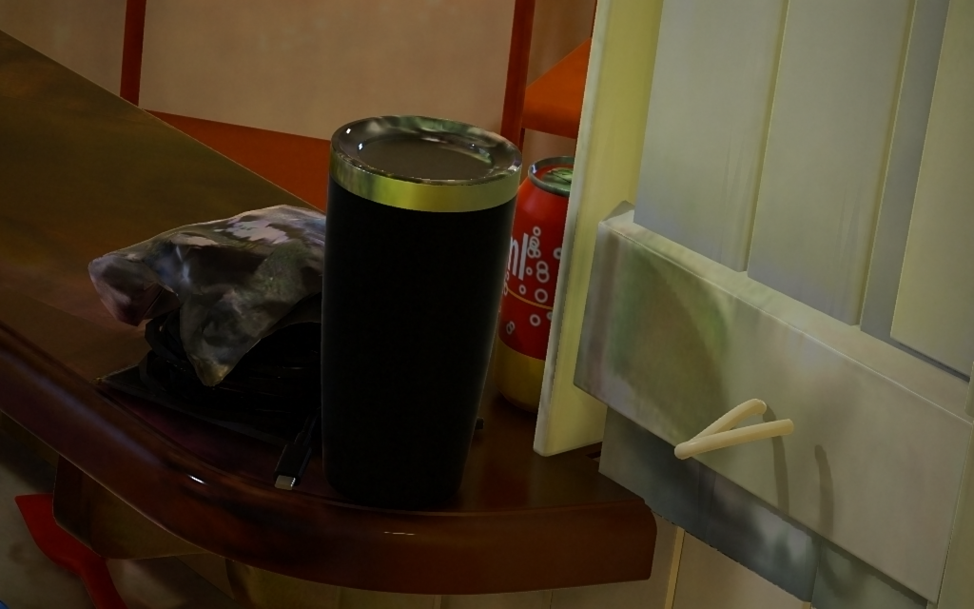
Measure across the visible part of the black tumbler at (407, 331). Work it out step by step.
Physical span ≈ 8.1 cm
Edge pixels: (321, 323), (493, 340)
Span in pixels = √((493 − 321)² + (340 − 323)²) = 173 px
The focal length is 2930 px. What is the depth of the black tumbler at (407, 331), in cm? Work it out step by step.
Distance = focal length × physical span / span in pixels = 2930 × 8.1 / 173 = 137.2 cm
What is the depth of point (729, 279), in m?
1.360
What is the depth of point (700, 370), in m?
1.376
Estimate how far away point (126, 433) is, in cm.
145.4
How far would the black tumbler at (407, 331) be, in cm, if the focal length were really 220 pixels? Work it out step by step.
Distance = focal length × physical span / span in pixels = 220 × 8.1 / 173 = 10.3 cm
